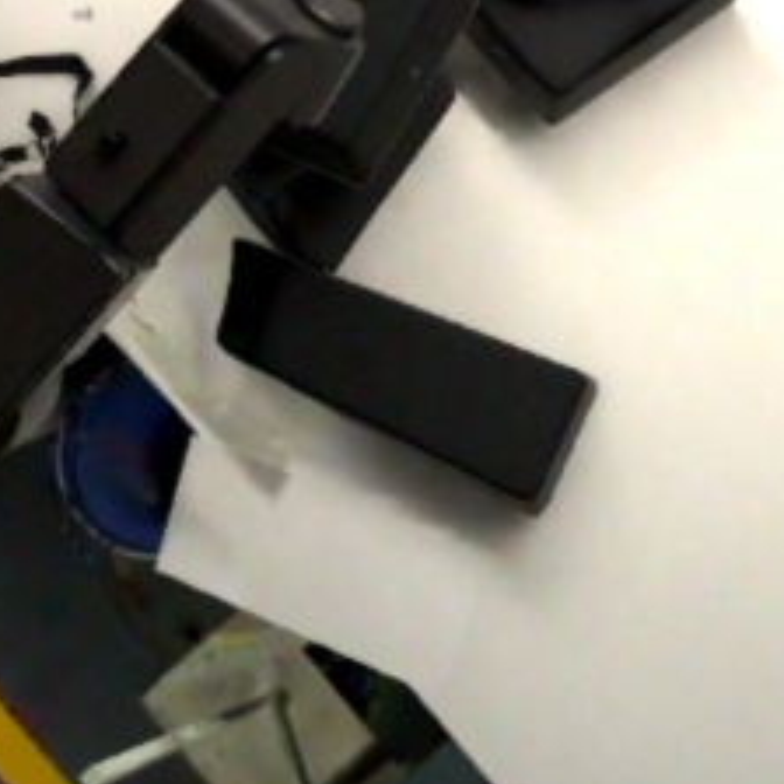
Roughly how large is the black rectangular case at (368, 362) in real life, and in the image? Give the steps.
True span ≈ 32.8 cm
Endpoints: (224, 300), (572, 451)
Apparent span = √((572 - 224)² + (451 - 300)²) = 379 px
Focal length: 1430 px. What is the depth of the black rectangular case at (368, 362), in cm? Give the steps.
Depth = focal length · true span / apparent span = 1430 · 32.8 / 379 = 123.8 cm
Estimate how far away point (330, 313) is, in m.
1.231
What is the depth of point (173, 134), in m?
0.801
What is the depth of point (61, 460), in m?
1.741
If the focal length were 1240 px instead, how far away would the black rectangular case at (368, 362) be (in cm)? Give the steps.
Depth = focal length · true span / apparent span = 1240 · 32.8 / 379 = 107.3 cm
